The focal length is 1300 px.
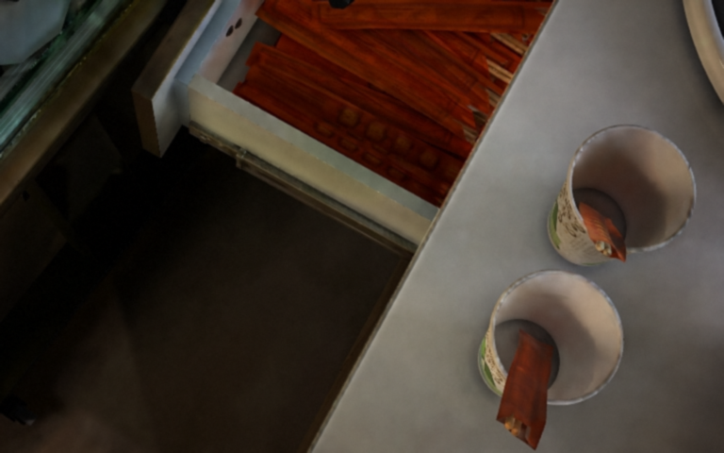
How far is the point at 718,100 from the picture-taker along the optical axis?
103.2cm

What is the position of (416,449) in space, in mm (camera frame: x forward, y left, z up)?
(940, -39, -161)

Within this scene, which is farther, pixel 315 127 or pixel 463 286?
pixel 315 127

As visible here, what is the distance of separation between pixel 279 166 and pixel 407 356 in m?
0.249

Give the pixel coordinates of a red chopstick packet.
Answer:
(602, 232)

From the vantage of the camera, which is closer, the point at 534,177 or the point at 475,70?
the point at 534,177

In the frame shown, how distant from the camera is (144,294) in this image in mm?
1816

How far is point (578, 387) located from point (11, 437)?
107.6 centimetres

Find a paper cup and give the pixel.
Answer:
[565,325]

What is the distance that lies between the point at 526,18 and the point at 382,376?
1.270 feet

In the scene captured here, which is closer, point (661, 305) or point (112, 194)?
point (661, 305)

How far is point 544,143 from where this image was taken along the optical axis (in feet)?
3.304

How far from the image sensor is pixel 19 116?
1.068 meters

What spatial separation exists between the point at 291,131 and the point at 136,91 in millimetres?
128

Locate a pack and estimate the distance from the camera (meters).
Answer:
[513,63], 1.168 meters

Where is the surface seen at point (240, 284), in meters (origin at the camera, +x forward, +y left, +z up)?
(1.834, 0.170, -0.082)

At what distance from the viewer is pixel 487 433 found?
949mm

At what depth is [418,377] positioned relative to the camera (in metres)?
0.953

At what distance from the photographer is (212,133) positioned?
1132mm

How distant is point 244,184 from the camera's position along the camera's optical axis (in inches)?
73.58
